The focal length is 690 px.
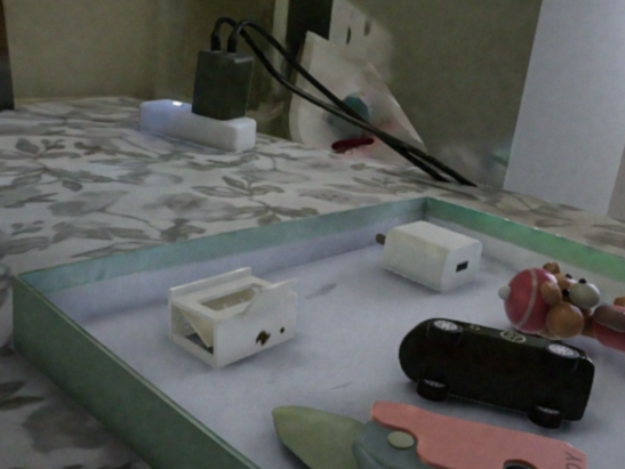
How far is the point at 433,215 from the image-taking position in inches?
19.11

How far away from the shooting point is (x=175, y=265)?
341 mm

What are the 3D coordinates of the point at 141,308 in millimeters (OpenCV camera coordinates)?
(-82, 35, 328)

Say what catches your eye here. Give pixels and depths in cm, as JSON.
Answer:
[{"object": "white usb wall charger", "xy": [450, 259], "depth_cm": 38.5}, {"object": "black block", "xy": [229, 91], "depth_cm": 66.7}, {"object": "black toy car", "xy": [490, 369], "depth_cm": 27.5}]

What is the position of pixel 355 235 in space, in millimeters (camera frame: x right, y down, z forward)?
(28, 1, 439)

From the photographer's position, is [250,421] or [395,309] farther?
[395,309]

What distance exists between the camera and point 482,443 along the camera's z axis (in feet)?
0.750

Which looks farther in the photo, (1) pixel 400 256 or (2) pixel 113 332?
(1) pixel 400 256

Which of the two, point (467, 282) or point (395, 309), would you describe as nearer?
point (395, 309)

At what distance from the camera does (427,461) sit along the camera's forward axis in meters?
0.218

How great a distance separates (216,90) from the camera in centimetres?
66.8

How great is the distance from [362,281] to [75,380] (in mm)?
184

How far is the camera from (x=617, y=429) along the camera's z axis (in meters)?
0.278

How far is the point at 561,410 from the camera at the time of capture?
10.73 inches

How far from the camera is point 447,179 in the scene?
0.670 meters

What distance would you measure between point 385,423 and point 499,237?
0.249 metres

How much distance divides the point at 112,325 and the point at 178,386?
57mm

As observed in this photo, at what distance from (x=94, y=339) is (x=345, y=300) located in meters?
0.157
